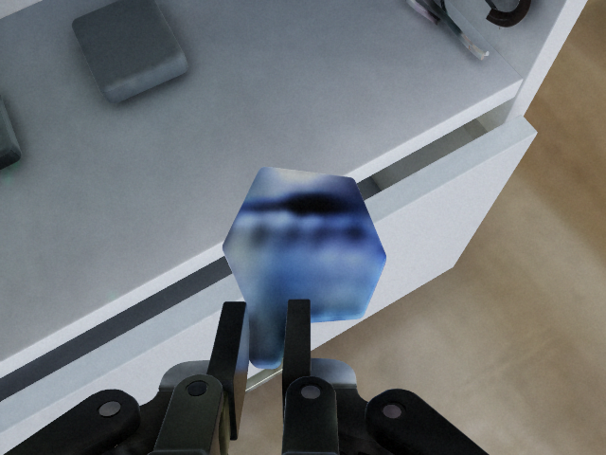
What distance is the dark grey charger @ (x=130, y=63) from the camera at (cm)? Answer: 33
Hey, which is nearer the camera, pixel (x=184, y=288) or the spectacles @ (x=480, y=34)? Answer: spectacles @ (x=480, y=34)
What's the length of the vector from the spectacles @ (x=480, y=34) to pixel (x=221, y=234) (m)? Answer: 0.20
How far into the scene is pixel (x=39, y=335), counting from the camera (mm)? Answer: 278
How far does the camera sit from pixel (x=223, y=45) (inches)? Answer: 14
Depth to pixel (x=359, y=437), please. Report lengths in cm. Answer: 11
